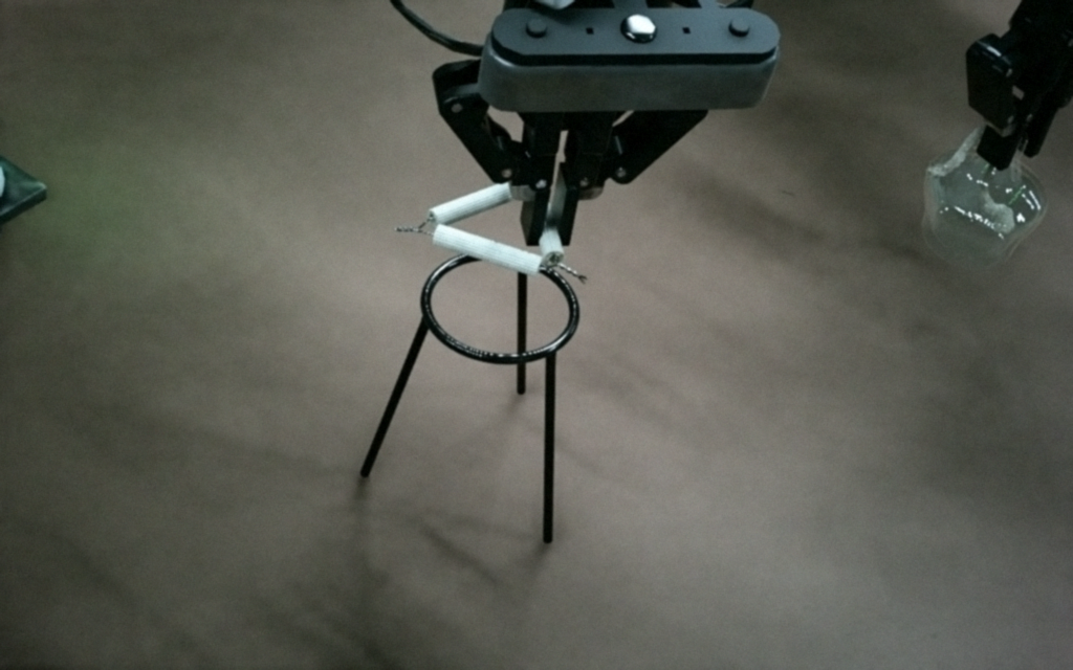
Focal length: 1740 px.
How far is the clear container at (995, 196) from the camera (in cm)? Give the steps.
Real size ~ 7.8 cm
Edges: (924, 193), (1047, 199)
Apparent size = sqrt((1047 - 924)**2 + (199 - 193)**2) = 123 px
Distance = focal length * real size / apparent size = 1740 * 7.8 / 123 = 110.3 cm
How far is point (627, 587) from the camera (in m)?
0.935
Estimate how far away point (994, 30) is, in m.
1.378
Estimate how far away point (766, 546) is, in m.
0.969
